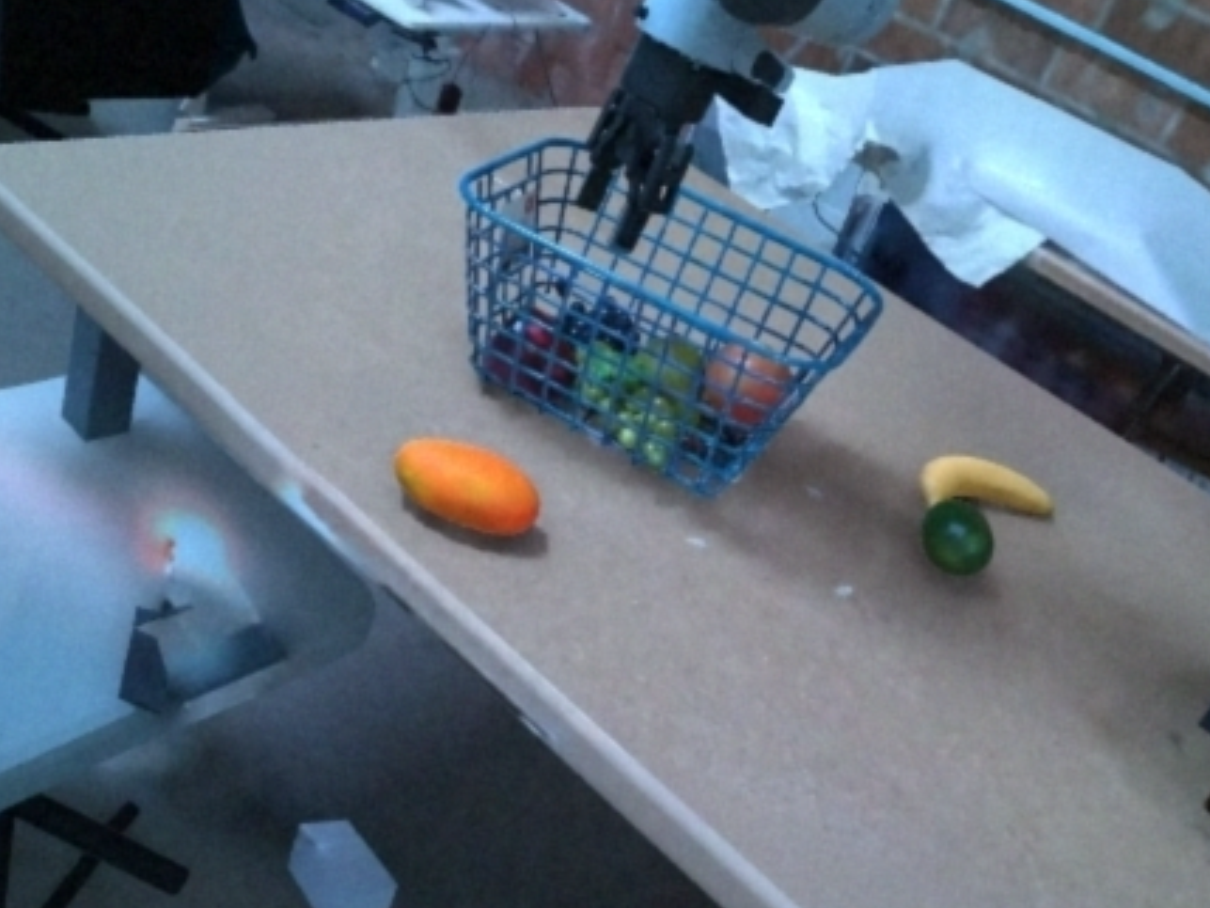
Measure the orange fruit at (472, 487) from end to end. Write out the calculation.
True size ≈ 10.9 cm
Opposite edges: (395, 462), (538, 509)
Size in the image = √((538 − 395)² + (509 − 462)²) = 151 px
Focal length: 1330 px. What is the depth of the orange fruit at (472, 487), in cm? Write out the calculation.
Distance from the camera = focal length × true size / size in the image = 1330 × 10.9 / 151 = 96.0 cm
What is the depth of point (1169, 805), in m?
0.987
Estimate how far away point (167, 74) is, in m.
2.634
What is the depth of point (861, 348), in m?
1.494
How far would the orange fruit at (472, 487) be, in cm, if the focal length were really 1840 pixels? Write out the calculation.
Distance from the camera = focal length × true size / size in the image = 1840 × 10.9 / 151 = 132.8 cm
